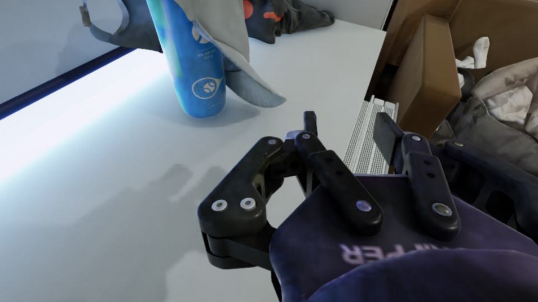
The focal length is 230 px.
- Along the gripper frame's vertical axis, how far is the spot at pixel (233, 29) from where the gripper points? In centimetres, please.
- It's 6 cm up in the gripper's frame.
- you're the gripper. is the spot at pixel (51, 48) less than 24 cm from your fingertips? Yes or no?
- No.
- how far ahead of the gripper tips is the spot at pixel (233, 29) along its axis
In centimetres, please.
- Looks like 13 cm.
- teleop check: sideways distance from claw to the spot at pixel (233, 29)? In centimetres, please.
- From here, 11 cm left.
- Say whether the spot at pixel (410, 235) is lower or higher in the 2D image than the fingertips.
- The spot at pixel (410, 235) is lower in the 2D image.
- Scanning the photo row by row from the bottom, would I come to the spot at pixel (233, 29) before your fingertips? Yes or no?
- No.
